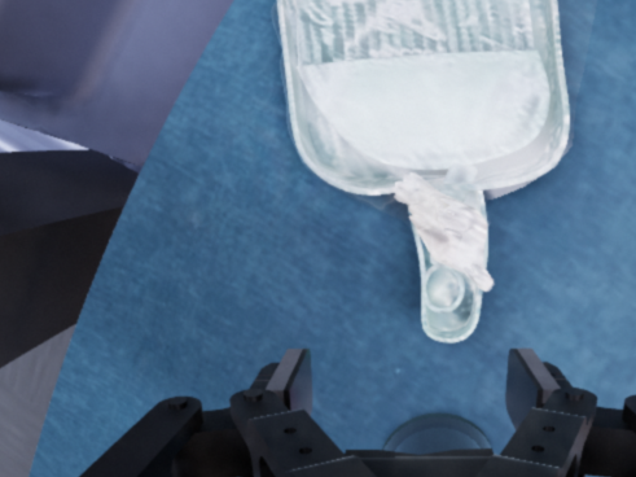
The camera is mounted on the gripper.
Operator: What's the distance between the light green dustpan at (448, 119) and the spot at (560, 456), in mm? Use a full sentence.
Robot: As the crow flies, the light green dustpan at (448, 119) to the spot at (560, 456) is 203 millimeters.
Operator: For the light green dustpan at (448, 119) and the spot at (560, 456), which is farther from the camera? Use a full sentence.
Robot: As for the light green dustpan at (448, 119) and the spot at (560, 456), the farther away is the light green dustpan at (448, 119).
Operator: Give me the range from the camera to the spot at (88, 26). (Unit: mm) Use a full sentence.
Robot: The camera depth at the spot at (88, 26) is 455 millimeters.
Operator: Let me check the distance from the spot at (438, 307) to the spot at (170, 463). (Unit: mm) Use a full sentence.
Robot: The distance separating the spot at (438, 307) and the spot at (170, 463) is roughly 182 millimeters.
Operator: So how far away from us is the spot at (169, 66) in this picture, in mm? Use a full sentence.
Robot: Along the camera's viewing axis, the spot at (169, 66) is 536 millimeters out.
